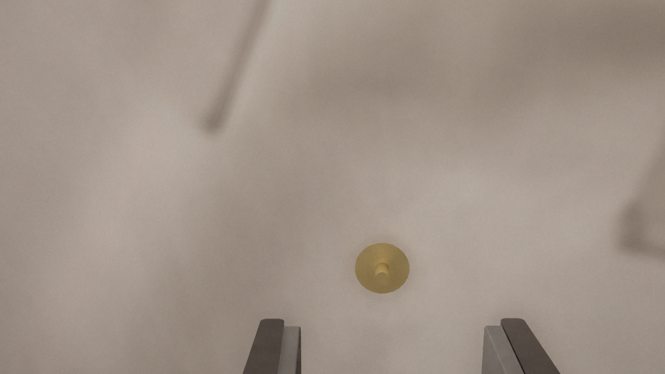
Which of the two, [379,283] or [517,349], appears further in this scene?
[379,283]

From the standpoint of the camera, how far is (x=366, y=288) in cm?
17.1

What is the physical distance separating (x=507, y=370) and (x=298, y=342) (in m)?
0.036

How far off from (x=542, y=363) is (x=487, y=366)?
0.047ft

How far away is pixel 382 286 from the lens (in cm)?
17.1

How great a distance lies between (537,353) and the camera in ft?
0.425

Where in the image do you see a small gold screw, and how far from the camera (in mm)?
(393,271), 170 mm

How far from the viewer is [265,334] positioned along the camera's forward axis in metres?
0.136

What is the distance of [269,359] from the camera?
0.128 m

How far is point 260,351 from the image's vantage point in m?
0.130

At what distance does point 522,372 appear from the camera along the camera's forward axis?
124 mm

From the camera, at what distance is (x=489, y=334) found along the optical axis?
0.451 ft

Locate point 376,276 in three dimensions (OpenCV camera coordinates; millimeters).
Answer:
(9, 19, 164)

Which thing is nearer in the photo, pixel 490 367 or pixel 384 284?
pixel 490 367

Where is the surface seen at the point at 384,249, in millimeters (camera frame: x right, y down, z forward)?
(11, 14, 169)

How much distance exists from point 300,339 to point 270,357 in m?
0.011
